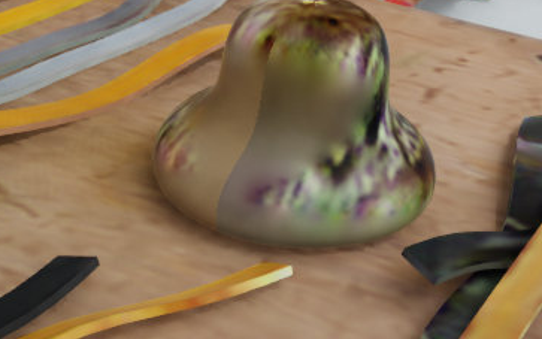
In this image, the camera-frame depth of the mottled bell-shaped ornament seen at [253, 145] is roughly 262 millimetres.
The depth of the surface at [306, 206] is 256 millimetres.
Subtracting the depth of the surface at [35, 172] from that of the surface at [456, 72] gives 78 millimetres.
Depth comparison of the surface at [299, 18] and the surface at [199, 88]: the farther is the surface at [199, 88].
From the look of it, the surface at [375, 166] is 264 millimetres from the camera.
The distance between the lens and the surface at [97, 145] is 296 millimetres.
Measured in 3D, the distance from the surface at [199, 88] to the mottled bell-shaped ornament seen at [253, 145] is 73 millimetres.
